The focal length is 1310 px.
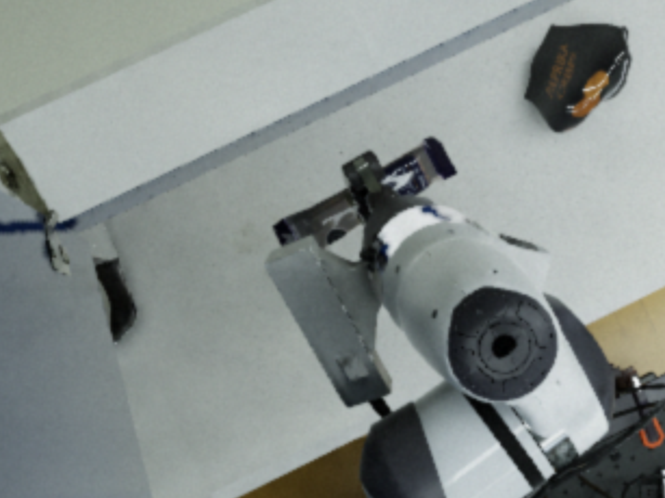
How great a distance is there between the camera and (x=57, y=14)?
76.1 cm

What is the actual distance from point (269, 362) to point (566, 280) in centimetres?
40.7

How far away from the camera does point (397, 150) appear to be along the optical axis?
1.742 m

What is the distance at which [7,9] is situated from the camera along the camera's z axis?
29.98 inches

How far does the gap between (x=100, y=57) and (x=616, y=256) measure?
3.596ft

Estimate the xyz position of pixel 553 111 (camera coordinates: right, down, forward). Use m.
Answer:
(0.287, -0.179, 1.691)

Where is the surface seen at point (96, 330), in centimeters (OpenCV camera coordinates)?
(-19.2, 6.7, 108.1)

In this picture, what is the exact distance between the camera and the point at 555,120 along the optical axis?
1.691 metres

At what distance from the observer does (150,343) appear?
5.634 feet

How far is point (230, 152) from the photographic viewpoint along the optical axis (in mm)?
1124

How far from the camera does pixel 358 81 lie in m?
1.093

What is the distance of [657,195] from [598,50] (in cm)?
21.1

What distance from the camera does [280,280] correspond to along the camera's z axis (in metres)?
0.930

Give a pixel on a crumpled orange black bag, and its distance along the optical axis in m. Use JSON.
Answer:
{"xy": [575, 66], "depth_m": 1.696}

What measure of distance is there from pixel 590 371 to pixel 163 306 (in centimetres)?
96.3

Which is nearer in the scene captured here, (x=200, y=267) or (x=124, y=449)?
(x=124, y=449)

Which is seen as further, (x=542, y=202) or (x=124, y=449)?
(x=542, y=202)
